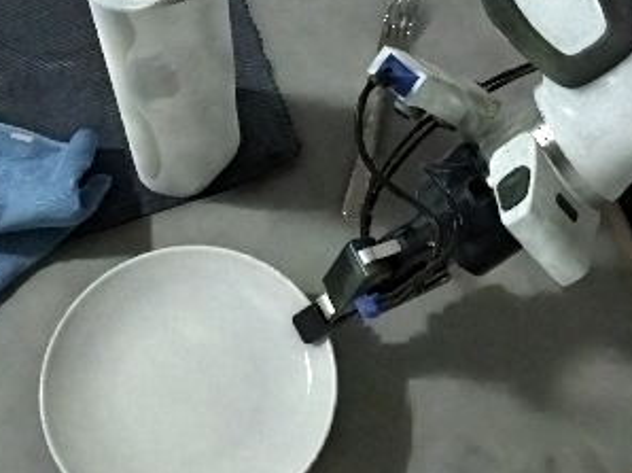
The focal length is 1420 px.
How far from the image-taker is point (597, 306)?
104.3 cm

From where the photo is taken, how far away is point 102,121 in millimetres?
1078

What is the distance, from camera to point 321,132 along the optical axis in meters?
1.089

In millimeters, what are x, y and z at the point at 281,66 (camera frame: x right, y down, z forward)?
(-27, -132, 1107)

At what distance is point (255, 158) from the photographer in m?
1.067

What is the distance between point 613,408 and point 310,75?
0.345 m

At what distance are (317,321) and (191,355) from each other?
89mm

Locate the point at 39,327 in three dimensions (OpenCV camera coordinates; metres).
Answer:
(-0.197, 0.065, 1.034)

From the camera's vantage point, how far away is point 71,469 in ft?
3.083

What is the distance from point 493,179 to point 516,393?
223mm

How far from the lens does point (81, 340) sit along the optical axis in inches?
38.41

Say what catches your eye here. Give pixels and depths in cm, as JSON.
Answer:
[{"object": "white paper towel roll", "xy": [153, 26], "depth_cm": 82.3}, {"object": "white plate", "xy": [198, 363], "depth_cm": 97.4}]

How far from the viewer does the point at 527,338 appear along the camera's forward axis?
1034mm

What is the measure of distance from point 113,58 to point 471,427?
36.7cm

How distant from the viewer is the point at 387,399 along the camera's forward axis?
1018mm
